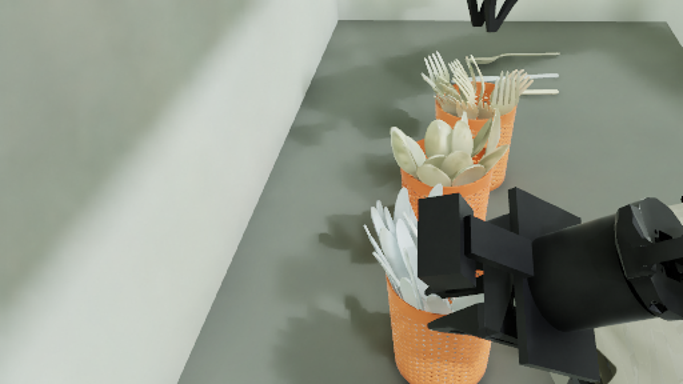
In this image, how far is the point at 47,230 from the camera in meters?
0.37

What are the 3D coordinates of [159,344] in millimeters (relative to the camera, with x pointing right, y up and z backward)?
(-154, -129, -518)

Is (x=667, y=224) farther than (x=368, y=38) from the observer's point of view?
No

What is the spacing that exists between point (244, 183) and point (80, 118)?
325 millimetres

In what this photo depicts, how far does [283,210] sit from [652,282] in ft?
1.67

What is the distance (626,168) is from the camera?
0.76 m

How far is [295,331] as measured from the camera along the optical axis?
23.39 inches

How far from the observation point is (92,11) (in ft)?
1.32

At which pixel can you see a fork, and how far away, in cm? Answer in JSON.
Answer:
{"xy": [446, 72], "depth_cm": 71.0}

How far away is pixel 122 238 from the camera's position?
452mm

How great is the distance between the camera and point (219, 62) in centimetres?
62.2

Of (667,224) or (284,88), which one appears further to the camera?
(284,88)

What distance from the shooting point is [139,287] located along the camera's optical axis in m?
0.48

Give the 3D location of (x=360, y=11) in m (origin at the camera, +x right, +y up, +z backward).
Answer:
(0.038, 0.354, -1.204)

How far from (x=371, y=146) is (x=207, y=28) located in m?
0.32

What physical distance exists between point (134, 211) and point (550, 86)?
70.0cm

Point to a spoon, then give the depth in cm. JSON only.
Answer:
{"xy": [494, 142], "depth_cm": 59.8}

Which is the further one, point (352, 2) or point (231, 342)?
point (352, 2)

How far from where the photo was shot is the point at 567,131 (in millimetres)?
841
